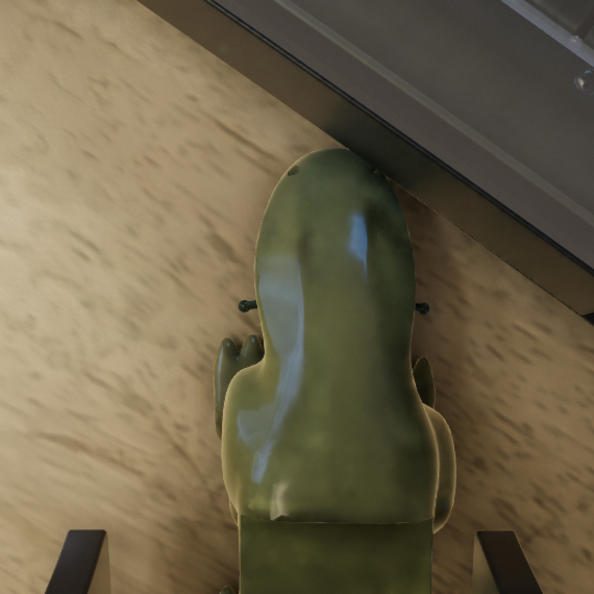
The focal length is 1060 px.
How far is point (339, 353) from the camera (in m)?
0.179
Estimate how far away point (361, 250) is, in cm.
18.6
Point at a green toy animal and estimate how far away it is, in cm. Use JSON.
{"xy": [335, 449], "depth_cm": 17.4}
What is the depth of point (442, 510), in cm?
18.9
